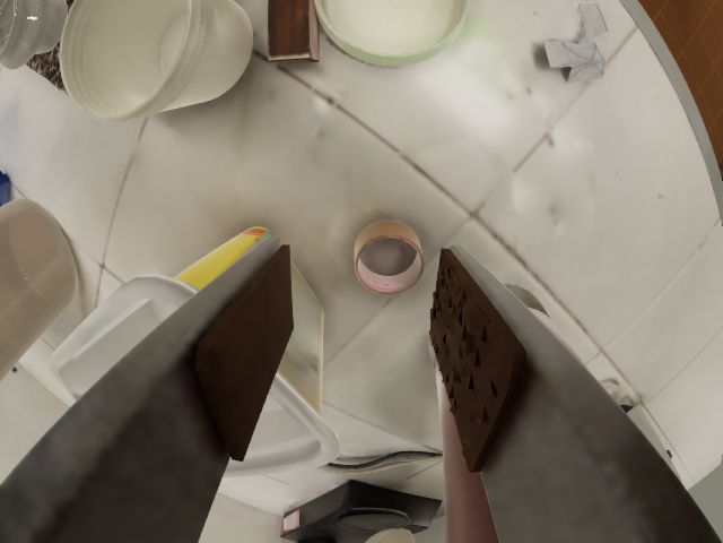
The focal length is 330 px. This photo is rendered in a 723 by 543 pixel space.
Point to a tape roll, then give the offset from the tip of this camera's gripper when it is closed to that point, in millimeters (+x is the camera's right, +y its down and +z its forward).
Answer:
(389, 286), offset (13, 2, 69)

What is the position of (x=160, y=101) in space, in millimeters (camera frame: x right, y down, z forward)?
(-58, -49, 74)

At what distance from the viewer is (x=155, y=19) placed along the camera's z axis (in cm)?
8.9

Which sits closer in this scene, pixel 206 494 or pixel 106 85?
pixel 206 494

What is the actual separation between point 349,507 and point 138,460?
0.313m

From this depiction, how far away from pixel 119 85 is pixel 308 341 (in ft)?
0.435

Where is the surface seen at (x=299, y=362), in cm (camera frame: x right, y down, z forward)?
(-2.4, 3.5, 12.1)

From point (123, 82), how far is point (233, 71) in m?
0.046

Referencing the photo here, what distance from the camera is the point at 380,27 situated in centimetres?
10.5

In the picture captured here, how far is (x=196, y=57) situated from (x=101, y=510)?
98 millimetres

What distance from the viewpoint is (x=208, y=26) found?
0.067m

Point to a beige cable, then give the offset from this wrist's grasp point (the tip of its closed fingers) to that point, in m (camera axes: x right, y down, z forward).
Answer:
(338,472), offset (-0.020, 0.163, 0.153)

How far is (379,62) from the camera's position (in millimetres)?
110

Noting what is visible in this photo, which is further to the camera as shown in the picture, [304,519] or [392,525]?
[304,519]

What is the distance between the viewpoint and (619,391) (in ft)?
0.694

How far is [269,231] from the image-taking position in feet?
0.491

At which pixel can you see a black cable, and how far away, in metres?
[408,454], 0.247 metres

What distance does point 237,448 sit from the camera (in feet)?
0.146

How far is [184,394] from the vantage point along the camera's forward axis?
0.035 meters

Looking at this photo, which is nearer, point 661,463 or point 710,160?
point 661,463
